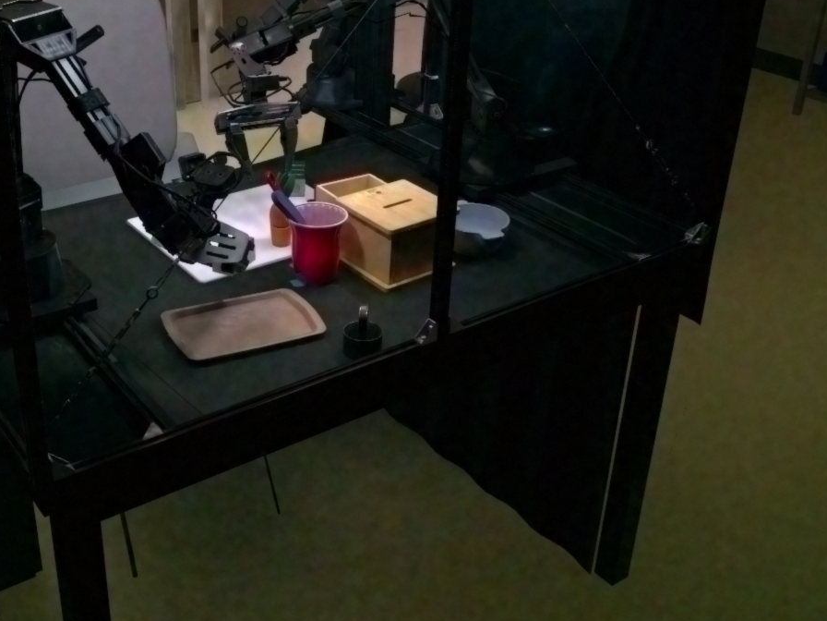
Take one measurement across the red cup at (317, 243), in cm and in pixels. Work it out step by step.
True size: about 13.5 cm
Opposite edges: (315, 201), (320, 283)
Apparent size = sqrt((320 - 315)^2 + (283 - 201)^2) = 82 px
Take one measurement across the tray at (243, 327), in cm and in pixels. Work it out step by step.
True size: about 22.7 cm
Opposite edges: (170, 338), (315, 310)
Apparent size = sqrt((315 - 170)^2 + (338 - 310)^2) = 148 px
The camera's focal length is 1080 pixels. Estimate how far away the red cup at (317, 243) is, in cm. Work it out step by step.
Depth = focal length * true size / apparent size = 1080 * 13.5 / 82 = 177.8 cm
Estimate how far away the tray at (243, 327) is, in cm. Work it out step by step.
Depth = focal length * true size / apparent size = 1080 * 22.7 / 148 = 165.6 cm
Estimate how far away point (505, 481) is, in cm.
238.2
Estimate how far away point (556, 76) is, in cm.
213.6
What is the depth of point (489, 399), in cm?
234.6
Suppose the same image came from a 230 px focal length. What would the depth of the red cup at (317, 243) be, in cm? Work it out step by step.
Depth = focal length * true size / apparent size = 230 * 13.5 / 82 = 37.9 cm
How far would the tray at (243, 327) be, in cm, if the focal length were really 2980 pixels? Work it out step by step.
Depth = focal length * true size / apparent size = 2980 * 22.7 / 148 = 457.1 cm
